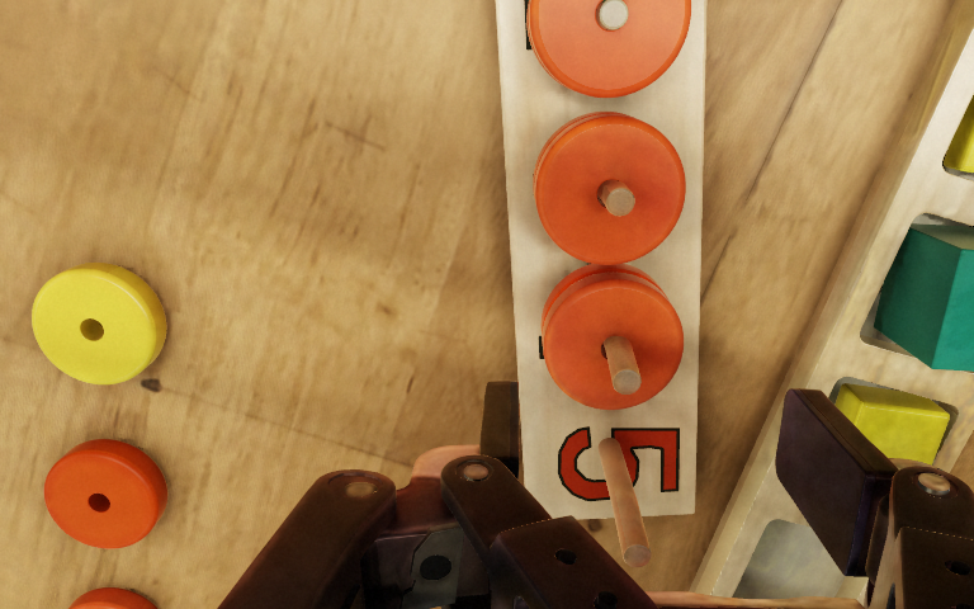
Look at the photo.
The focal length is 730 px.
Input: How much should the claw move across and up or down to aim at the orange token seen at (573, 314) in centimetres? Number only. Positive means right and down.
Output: (-1.4, -1.6)
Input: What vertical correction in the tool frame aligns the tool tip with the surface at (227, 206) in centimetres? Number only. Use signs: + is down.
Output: -3.7
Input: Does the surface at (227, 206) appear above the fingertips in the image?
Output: Yes.
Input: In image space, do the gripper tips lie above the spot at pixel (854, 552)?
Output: Yes.
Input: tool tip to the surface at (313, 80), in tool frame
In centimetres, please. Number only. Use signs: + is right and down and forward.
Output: (-8.5, -7.3, 5.8)
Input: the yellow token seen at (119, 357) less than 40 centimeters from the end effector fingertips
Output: Yes.
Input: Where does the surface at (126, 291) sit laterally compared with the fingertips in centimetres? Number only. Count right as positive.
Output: -14.2
